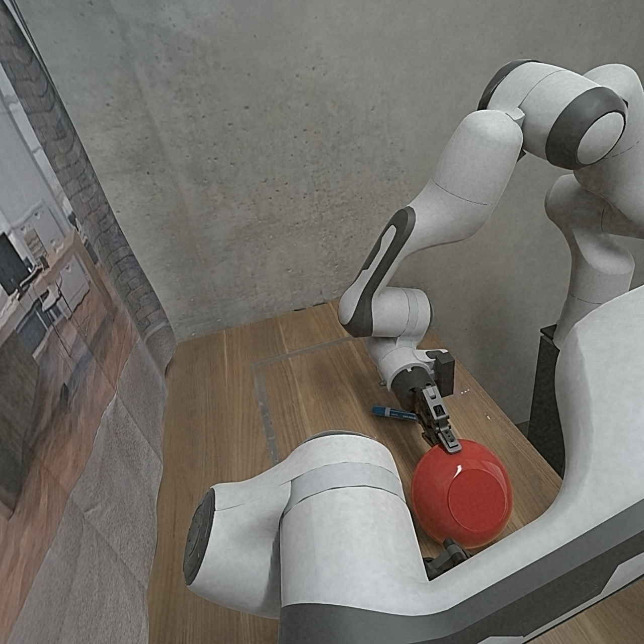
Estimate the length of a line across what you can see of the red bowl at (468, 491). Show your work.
True size ~ 15.0 cm
Opposite edges: (412, 505), (511, 484)
Size in pixels = sqrt((511 - 412)**2 + (505 - 484)**2) = 101 px
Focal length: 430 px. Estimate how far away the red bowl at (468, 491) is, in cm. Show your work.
Distance from the camera = focal length * true size / size in pixels = 430 * 15.0 / 101 = 63.9 cm
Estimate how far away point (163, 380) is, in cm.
100.0
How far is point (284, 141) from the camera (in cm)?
111.1
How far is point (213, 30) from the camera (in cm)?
96.2
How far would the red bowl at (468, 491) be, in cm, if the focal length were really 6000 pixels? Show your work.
Distance from the camera = focal length * true size / size in pixels = 6000 * 15.0 / 101 = 891.1 cm
